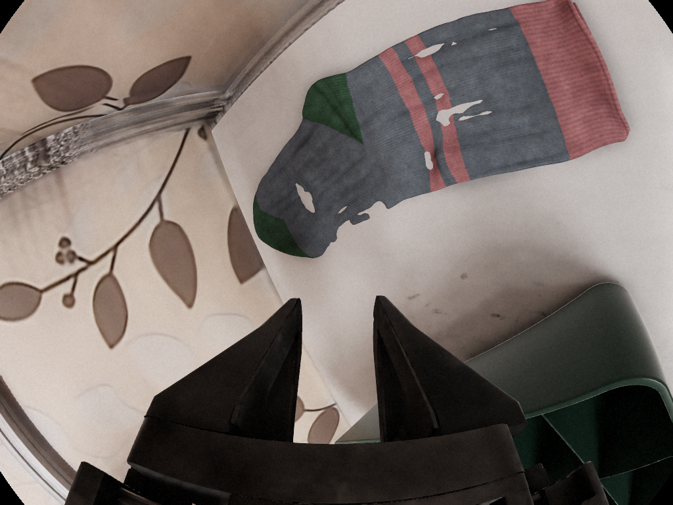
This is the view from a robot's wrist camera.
Please report how much more distance separates the camera from the surface at (445, 161) than from the surface at (566, 88). Approx. 6.0 centimeters.
Compute the depth of the blue sock seen at (388, 141) in camera coordinates. Approx. 16.2 centimeters.
The surface at (337, 212) or the surface at (445, 264): which one is farther away from the camera? The surface at (337, 212).
For the surface at (571, 401) and the surface at (320, 420), whose distance to the camera is larger? The surface at (320, 420).
distance camera the surface at (509, 6) Approx. 8.1 centimeters.
